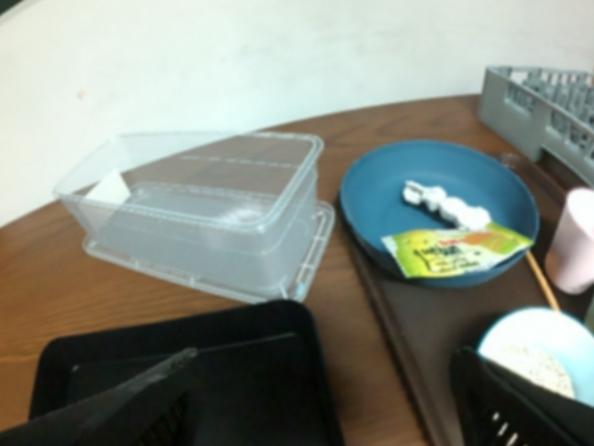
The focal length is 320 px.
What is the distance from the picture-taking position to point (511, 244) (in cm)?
22.7

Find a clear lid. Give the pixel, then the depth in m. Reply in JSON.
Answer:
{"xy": [326, 214], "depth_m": 0.369}

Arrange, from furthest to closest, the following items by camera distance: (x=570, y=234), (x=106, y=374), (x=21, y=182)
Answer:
(x=21, y=182) > (x=106, y=374) > (x=570, y=234)

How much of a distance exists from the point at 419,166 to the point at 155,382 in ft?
1.237

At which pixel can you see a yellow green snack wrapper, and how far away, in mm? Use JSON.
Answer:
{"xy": [467, 256], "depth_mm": 222}

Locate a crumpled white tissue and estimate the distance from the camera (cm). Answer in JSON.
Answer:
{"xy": [449, 207], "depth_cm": 29.5}

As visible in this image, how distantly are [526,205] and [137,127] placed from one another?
0.570 m

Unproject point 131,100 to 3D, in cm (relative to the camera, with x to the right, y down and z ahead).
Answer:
(-27.3, -20.2, 46.2)

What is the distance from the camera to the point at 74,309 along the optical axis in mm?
319

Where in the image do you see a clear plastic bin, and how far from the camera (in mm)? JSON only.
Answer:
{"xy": [196, 195], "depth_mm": 417}

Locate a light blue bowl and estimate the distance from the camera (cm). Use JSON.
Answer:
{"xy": [590, 375], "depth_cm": 15.4}

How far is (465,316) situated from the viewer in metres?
0.248

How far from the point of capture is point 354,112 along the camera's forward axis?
563 millimetres

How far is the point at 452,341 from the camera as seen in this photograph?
23.4cm

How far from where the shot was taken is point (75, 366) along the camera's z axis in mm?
258

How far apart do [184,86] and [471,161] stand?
0.437 m

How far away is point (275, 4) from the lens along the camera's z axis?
0.422m

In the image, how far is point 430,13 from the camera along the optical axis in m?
0.470

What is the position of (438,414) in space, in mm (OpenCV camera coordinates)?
(103, 141, 193)

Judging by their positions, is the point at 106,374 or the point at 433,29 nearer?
the point at 106,374

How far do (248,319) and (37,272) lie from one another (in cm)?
37.6

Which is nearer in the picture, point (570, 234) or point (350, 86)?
point (570, 234)
